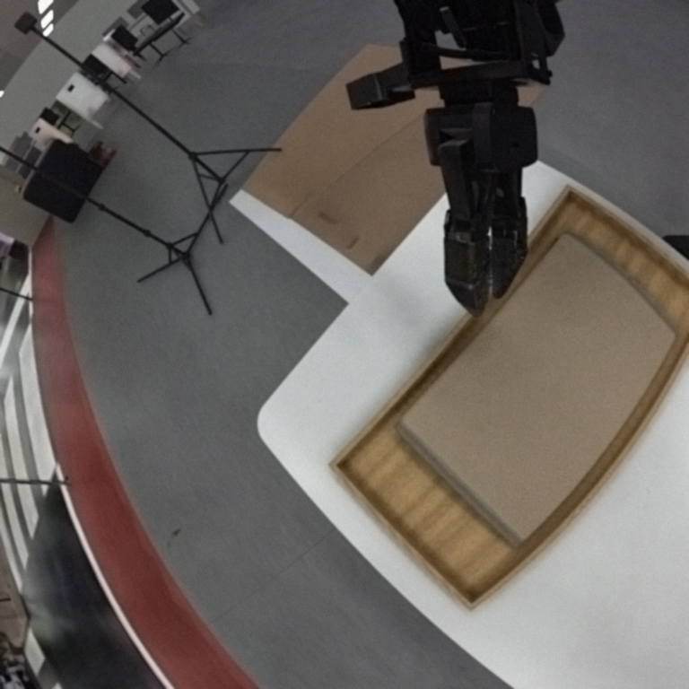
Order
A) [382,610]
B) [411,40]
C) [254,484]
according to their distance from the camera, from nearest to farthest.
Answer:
[411,40] < [382,610] < [254,484]

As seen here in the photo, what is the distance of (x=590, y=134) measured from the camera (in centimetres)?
111.4

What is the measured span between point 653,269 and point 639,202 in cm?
115.5

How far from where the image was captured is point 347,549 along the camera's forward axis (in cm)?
115.9

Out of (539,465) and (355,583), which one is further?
(355,583)

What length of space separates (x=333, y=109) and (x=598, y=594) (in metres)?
2.248

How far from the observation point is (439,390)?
1.235ft

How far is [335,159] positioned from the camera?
1602mm

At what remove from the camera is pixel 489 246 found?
0.235m

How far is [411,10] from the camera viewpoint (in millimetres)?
167

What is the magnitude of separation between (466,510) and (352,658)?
1.291m

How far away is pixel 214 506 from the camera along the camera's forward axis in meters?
1.425

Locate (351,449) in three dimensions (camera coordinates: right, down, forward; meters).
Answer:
(0.008, 0.129, 0.413)

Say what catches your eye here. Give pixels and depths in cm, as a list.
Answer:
- brown towel (527, 359): 35.1 cm
- tripod (195, 158): 153.5 cm
- wooden tray (420, 375): 40.1 cm

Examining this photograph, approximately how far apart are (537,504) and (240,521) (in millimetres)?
1380

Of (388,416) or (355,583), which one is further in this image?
(355,583)

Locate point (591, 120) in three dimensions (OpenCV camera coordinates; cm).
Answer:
(118.1, -107.0, 111.9)

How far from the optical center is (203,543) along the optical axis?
140.8cm
